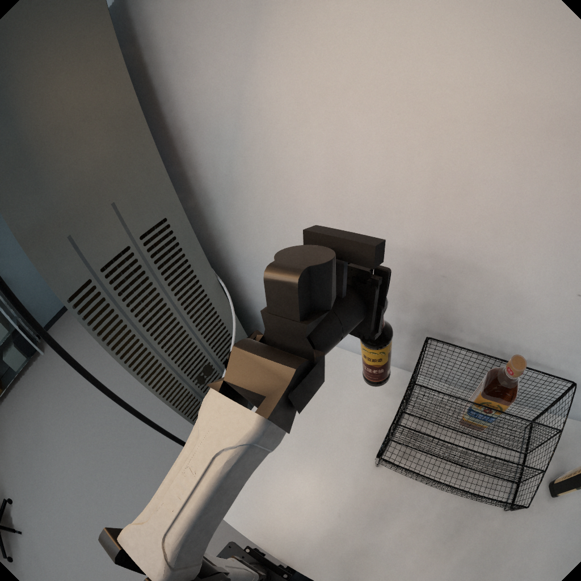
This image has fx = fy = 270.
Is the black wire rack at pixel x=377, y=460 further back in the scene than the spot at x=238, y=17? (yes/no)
Yes.
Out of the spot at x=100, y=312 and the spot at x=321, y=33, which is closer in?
From the camera's viewpoint, the closer of the spot at x=100, y=312 and the spot at x=321, y=33 is the spot at x=321, y=33.
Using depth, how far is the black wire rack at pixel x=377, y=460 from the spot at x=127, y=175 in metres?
The segment joining the black wire rack at pixel x=377, y=460 and the spot at x=127, y=175 has a length of 0.772 m.
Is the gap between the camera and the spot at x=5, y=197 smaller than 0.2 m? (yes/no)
No.
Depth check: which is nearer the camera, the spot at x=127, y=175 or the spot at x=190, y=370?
Comparing the spot at x=127, y=175 and the spot at x=190, y=370, the smaller distance from the camera belongs to the spot at x=127, y=175.
